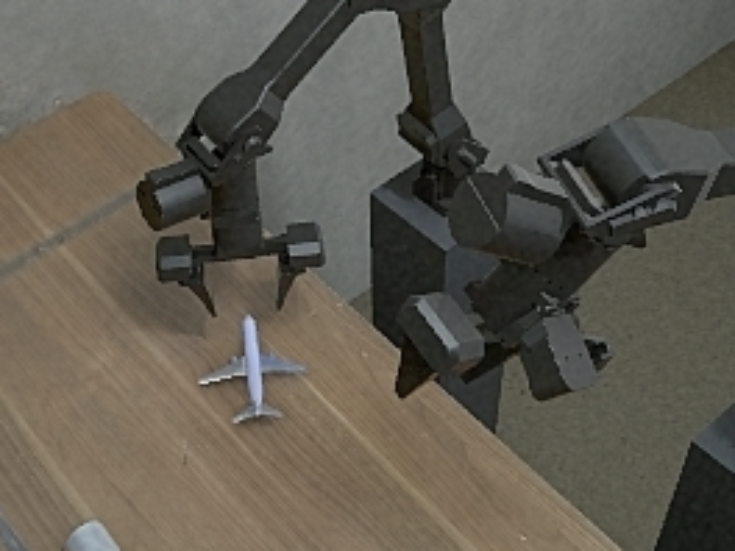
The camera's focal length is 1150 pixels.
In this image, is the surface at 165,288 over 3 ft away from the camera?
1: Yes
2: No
1

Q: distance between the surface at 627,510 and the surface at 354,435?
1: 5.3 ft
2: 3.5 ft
2

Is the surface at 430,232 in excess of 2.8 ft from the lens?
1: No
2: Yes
2

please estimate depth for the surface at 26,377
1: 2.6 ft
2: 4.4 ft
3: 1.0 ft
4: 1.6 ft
2

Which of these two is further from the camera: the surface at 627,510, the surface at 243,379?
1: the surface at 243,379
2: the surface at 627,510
2

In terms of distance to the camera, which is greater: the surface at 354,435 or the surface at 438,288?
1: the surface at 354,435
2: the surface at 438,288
2

